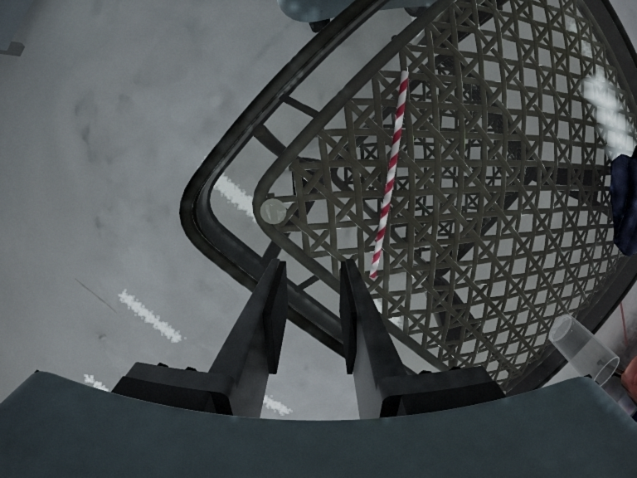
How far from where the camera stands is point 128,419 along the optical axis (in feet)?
0.129

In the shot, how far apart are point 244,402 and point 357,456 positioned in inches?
1.57

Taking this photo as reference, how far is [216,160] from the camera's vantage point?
10.16 inches

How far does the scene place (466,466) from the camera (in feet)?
0.105

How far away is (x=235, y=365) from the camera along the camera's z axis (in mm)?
69

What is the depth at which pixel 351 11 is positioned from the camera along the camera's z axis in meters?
0.212

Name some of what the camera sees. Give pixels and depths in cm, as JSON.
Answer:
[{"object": "clear drinking glass", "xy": [561, 334], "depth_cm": 32.5}]

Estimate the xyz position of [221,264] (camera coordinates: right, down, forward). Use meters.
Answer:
(-0.098, 0.026, 0.292)

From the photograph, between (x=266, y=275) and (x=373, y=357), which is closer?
(x=373, y=357)

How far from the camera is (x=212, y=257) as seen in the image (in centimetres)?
28.9

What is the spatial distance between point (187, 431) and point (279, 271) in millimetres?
94

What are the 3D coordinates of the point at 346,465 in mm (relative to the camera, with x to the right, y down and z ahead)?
(4, 33, 35)

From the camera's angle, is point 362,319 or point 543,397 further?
point 362,319

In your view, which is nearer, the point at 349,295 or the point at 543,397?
the point at 543,397

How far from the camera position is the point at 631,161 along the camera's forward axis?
0.256 metres

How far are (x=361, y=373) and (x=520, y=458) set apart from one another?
5.9 centimetres

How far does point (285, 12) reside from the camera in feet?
1.776

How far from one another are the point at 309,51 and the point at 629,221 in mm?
488
